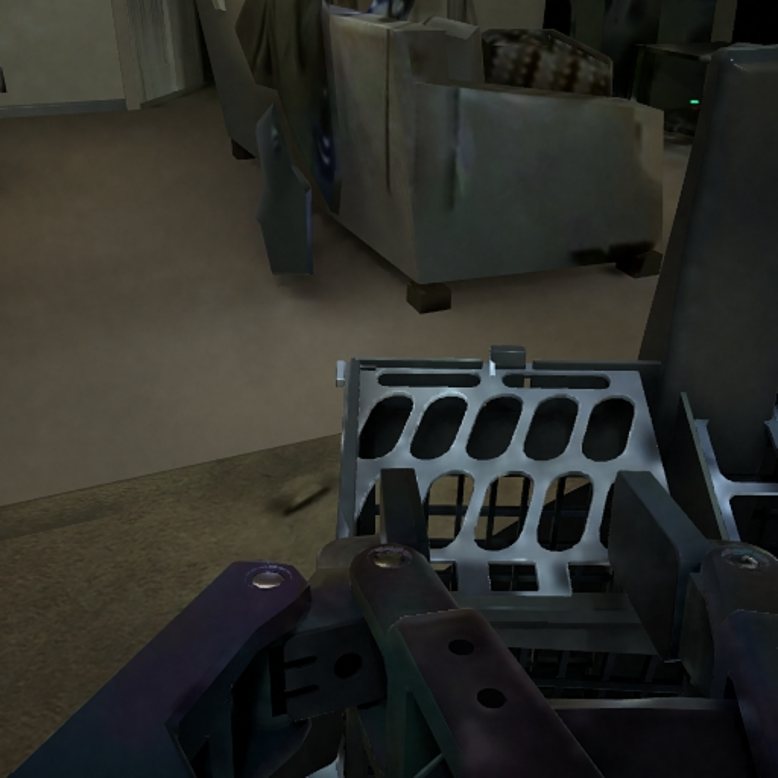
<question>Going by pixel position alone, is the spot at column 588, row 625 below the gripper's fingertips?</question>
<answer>yes</answer>
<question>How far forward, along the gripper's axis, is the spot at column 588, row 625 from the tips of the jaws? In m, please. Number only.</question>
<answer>0.014</answer>
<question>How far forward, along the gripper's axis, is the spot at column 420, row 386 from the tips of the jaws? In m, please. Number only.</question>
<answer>0.076</answer>
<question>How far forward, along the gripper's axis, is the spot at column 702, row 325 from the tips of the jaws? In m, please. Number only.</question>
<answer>0.067</answer>
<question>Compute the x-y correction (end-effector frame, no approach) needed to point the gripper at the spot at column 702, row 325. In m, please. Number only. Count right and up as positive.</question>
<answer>[0.066, 0.025]</answer>
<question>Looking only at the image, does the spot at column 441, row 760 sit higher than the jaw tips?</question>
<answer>no</answer>
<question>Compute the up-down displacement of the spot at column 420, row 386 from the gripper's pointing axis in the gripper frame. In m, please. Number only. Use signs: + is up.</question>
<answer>0.004</answer>
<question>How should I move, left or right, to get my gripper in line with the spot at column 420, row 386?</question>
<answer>left</answer>
